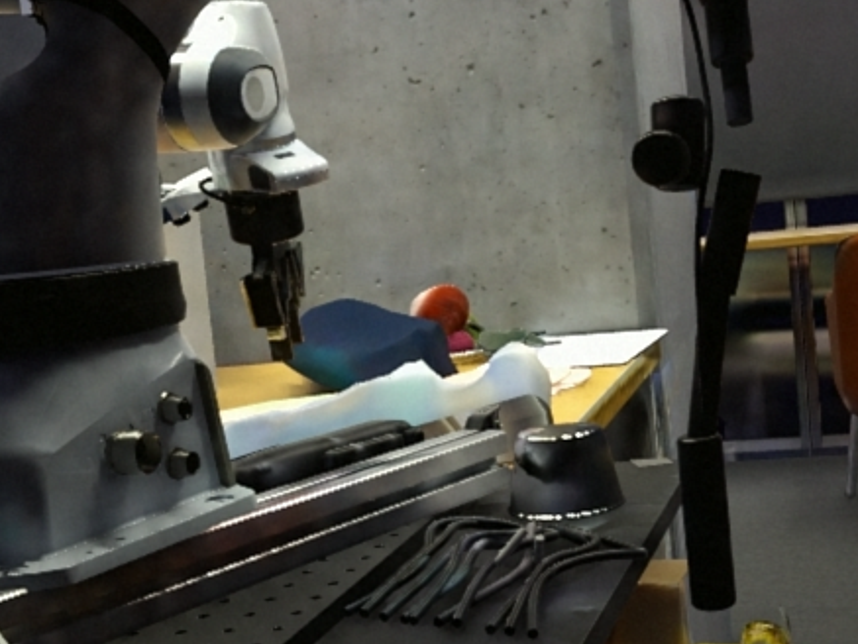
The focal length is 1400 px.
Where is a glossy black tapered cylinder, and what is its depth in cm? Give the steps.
Location: (574, 476)
Edges: (512, 477), (614, 464)
Apparent size = √((614 - 512)² + (477 - 464)²) = 103 px
Actual size ≈ 6.8 cm
Distance = focal length × actual size / apparent size = 1400 × 6.8 / 103 = 92.4 cm
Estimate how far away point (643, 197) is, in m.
2.014
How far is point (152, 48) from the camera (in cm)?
74.1
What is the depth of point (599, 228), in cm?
201.5
